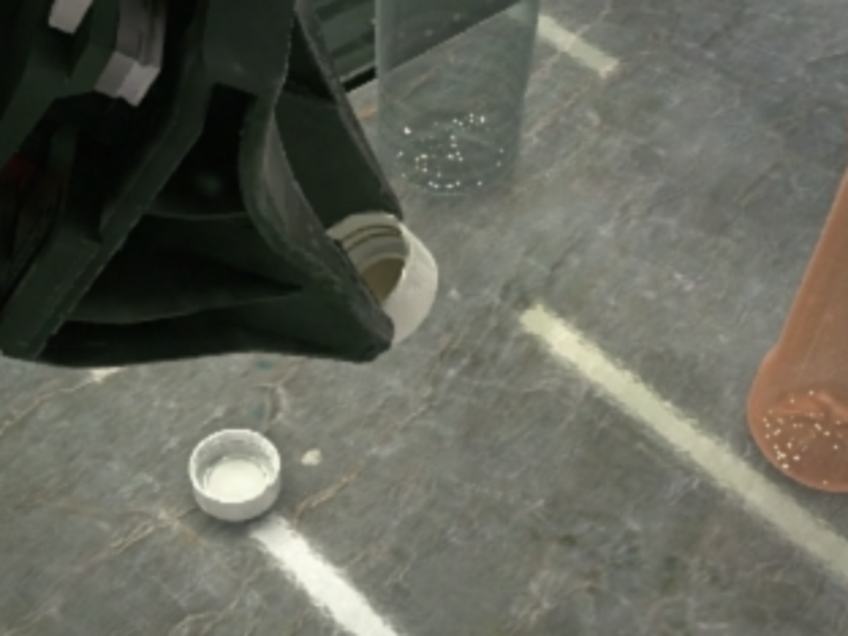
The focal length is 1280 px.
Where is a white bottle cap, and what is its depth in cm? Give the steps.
Pixel: (235, 460)
Opposite edges: (190, 475), (279, 475)
Span in pixels = 279 - 190 = 89 px
True span ≈ 3.1 cm
Depth = focal length * true span / span in pixels = 1280 * 3.1 / 89 = 44.6 cm
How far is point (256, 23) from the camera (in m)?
0.175
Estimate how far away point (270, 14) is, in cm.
17.7
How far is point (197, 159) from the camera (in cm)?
20.8
